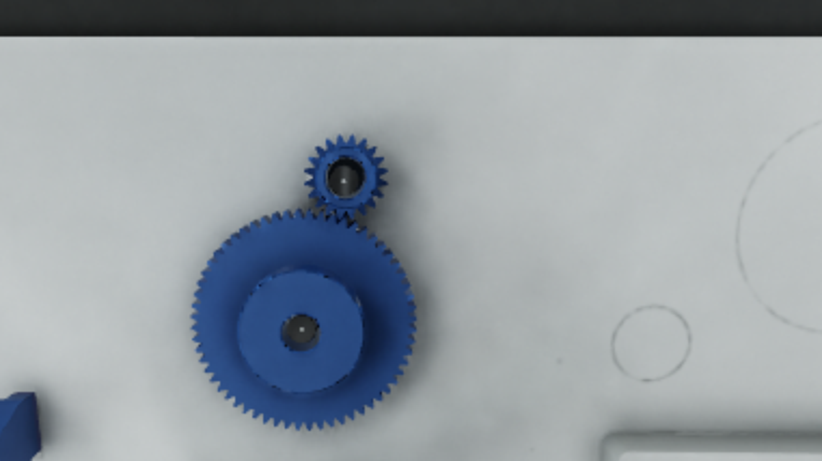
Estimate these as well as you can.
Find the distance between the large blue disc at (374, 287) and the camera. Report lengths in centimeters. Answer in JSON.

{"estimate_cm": 18.3}

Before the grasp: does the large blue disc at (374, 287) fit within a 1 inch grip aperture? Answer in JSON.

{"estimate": false}

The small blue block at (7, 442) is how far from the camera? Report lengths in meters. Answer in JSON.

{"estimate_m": 0.181}

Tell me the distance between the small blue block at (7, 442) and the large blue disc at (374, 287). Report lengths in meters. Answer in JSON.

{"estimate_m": 0.107}

